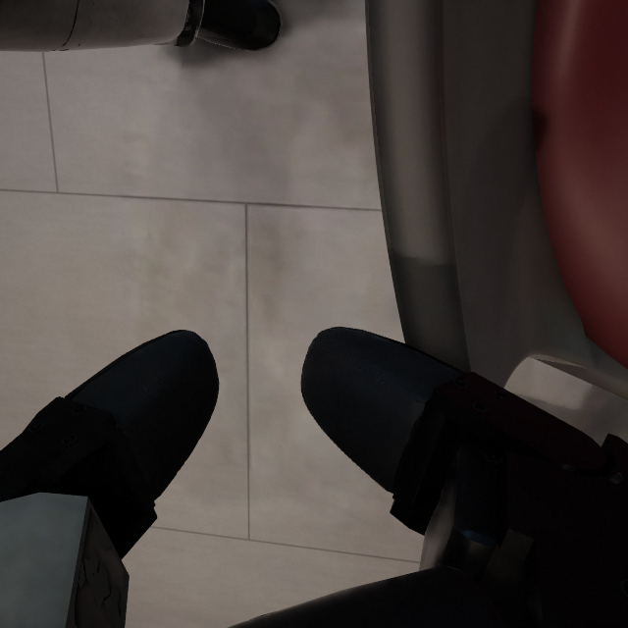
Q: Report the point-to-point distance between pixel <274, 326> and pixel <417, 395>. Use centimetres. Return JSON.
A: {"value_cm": 90.9}
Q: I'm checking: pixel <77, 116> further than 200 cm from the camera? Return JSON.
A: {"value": false}
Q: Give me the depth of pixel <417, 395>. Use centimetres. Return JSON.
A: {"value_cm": 11.0}
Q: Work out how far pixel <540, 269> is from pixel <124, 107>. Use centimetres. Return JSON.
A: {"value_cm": 79.8}
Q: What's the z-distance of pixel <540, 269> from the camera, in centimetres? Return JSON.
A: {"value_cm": 29.5}
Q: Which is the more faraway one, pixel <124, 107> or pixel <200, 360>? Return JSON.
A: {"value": "pixel <124, 107>"}
